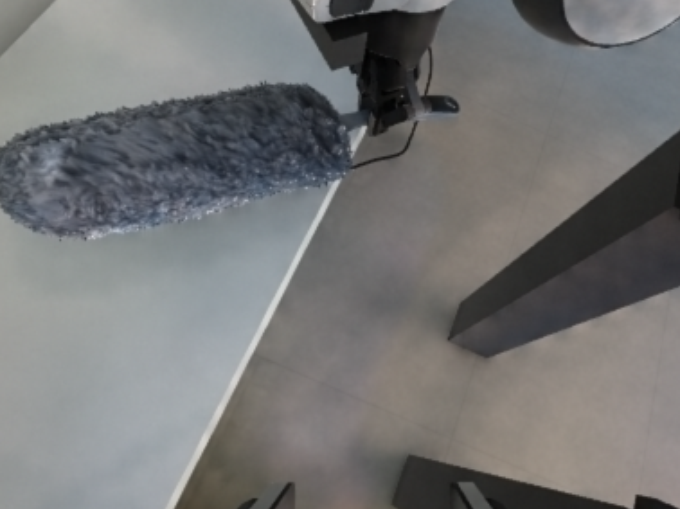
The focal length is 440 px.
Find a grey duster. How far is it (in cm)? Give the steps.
Position in the image: (258, 137)
Edges: (170, 99), (193, 219)
Span in the image = √((193 − 170)² + (219 − 99)²) = 122 px
Actual span ≈ 10.7 cm
Depth = focal length × actual span / span in the image = 440 × 10.7 / 122 = 38.6 cm
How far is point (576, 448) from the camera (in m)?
1.367
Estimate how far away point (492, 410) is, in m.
1.359
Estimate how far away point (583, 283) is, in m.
0.788
